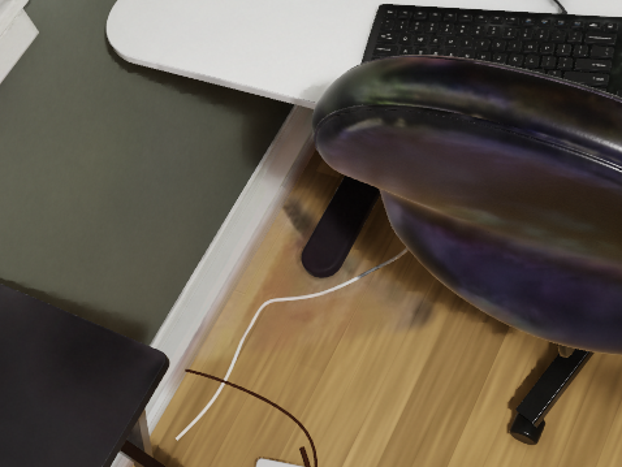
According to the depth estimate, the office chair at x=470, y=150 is 818 mm from the camera.
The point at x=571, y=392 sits 1705 mm from the camera.
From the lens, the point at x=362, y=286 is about 1914 mm away.
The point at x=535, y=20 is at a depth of 1162 mm.
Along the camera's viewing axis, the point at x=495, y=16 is 1179 mm out.
